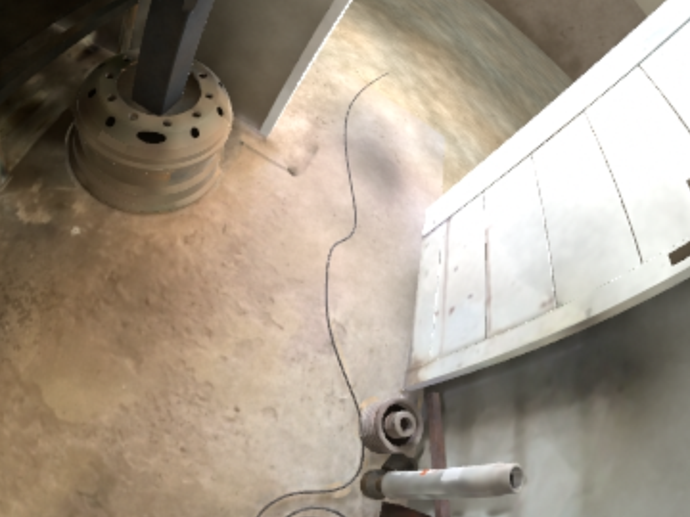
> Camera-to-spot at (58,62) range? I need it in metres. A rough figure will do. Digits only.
1.15
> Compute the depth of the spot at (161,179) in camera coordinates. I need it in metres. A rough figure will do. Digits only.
1.07
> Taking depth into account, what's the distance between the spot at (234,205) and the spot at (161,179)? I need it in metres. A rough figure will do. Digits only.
0.31
